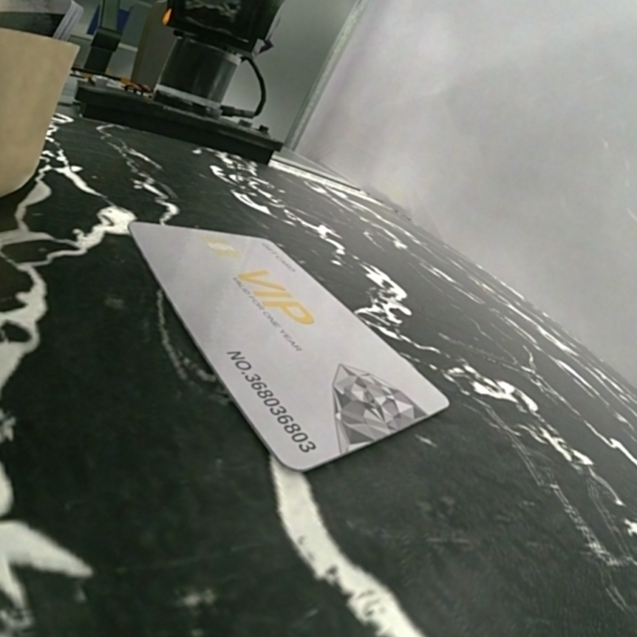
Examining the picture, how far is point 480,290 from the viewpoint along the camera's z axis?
25.4 cm

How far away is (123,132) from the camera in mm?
215

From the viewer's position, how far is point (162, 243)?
0.321ft

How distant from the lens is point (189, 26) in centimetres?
24.8

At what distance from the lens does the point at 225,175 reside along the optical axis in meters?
0.214

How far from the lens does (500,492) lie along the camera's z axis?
0.069 m

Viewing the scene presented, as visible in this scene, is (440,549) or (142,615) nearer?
(142,615)

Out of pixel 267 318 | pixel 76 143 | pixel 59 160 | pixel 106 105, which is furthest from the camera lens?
pixel 106 105

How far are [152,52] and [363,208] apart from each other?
4.886ft

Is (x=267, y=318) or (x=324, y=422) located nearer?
(x=324, y=422)

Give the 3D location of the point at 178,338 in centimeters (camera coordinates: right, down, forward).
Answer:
(-2.6, 0.4, 7.0)

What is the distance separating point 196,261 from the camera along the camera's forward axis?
0.098 m

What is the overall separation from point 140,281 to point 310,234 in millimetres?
107

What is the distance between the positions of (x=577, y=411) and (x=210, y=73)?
33.5 cm

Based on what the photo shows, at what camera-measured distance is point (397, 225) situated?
34.7cm

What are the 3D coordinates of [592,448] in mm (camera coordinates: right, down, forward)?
(96, 46, 108)

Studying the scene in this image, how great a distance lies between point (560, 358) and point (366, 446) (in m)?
0.188
